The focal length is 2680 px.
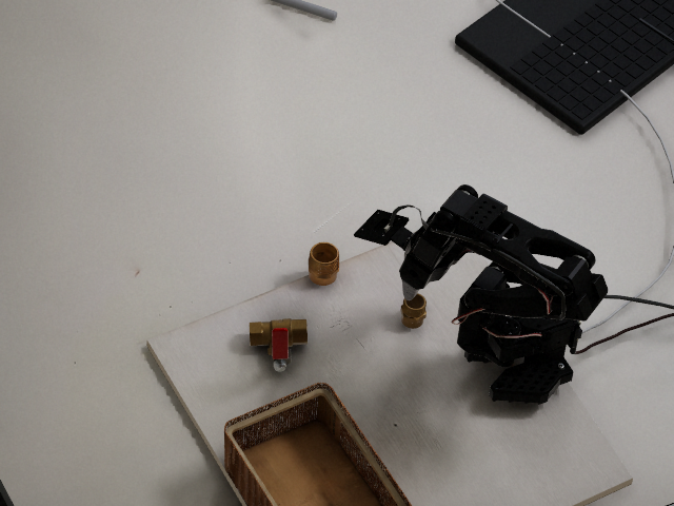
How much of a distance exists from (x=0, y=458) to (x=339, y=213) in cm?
48.9

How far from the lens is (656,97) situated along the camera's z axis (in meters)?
3.108

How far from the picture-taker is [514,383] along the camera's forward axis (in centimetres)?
277.4

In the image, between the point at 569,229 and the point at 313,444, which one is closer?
the point at 313,444

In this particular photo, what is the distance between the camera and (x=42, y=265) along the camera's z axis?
2.890 m

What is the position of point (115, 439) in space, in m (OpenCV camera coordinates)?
(-0.227, 0.191, 2.750)

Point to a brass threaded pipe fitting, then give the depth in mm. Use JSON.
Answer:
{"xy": [326, 257], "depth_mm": 2891}

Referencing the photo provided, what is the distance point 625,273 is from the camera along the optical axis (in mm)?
2935

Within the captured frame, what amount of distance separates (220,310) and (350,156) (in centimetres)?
27.5

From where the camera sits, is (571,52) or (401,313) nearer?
(401,313)

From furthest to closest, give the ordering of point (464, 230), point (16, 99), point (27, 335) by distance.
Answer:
1. point (16, 99)
2. point (27, 335)
3. point (464, 230)

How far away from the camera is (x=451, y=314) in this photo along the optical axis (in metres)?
2.869

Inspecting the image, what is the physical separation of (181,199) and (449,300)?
1.059ft

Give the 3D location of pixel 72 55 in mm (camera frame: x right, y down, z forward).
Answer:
(-305, -228, 3091)

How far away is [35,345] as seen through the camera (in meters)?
2.820

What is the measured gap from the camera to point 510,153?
3.038 m

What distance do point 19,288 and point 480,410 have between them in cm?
51.1

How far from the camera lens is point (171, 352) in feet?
9.227

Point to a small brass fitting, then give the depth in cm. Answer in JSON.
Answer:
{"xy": [418, 311], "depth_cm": 283.1}

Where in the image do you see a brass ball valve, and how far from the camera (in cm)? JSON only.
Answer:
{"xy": [260, 332], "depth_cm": 280.3}
